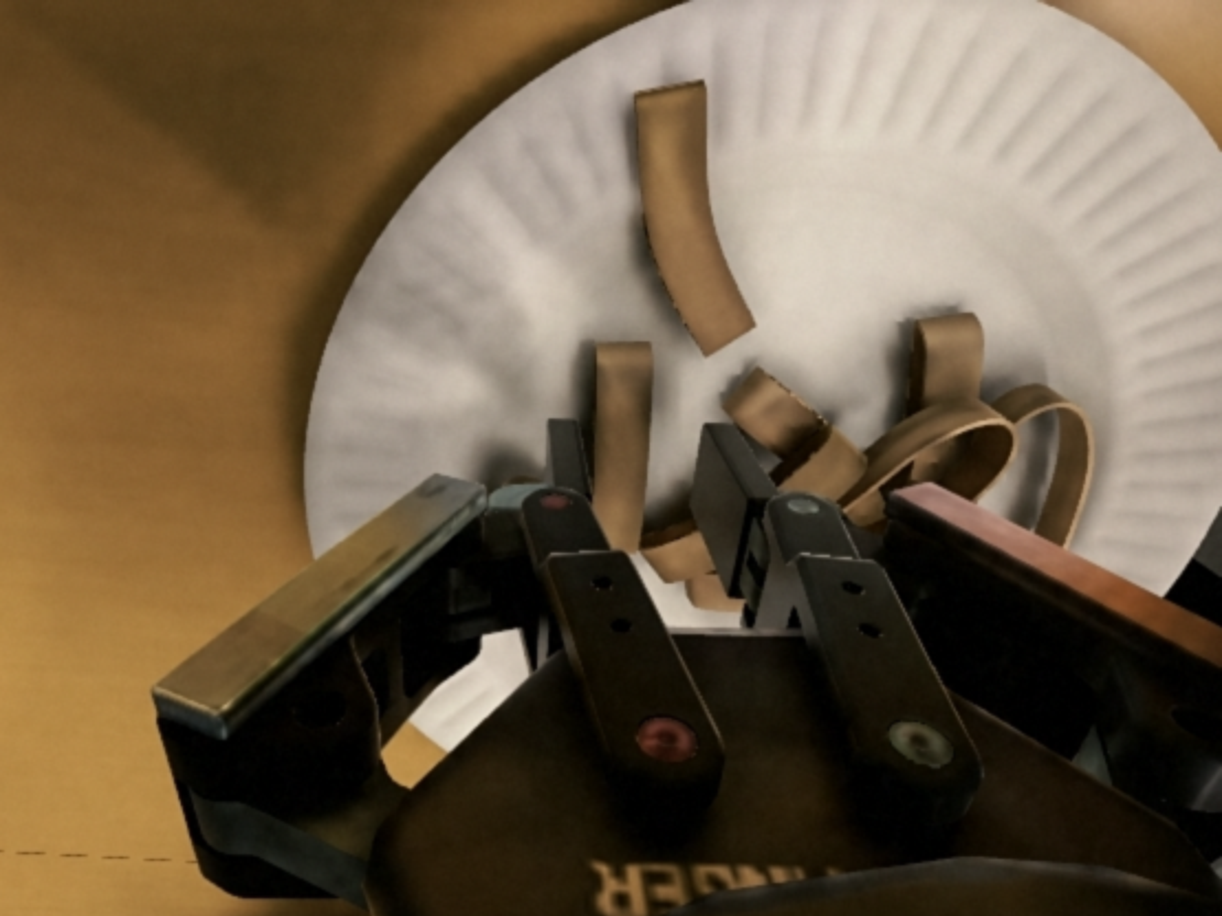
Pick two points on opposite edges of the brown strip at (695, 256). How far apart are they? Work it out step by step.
Real size ~ 5.5 cm
Edge pixels: (659, 86), (716, 352)
Size in the image = sqrt((716 - 659)**2 + (352 - 86)**2) = 272 px
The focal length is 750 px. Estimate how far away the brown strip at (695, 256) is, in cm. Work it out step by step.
Distance from the camera = focal length * real size / size in the image = 750 * 5.5 / 272 = 15.2 cm
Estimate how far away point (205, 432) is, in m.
0.19
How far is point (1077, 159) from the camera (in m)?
0.15
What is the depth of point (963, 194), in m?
0.15
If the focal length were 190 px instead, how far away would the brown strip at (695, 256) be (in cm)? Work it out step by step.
Distance from the camera = focal length * real size / size in the image = 190 * 5.5 / 272 = 3.8 cm
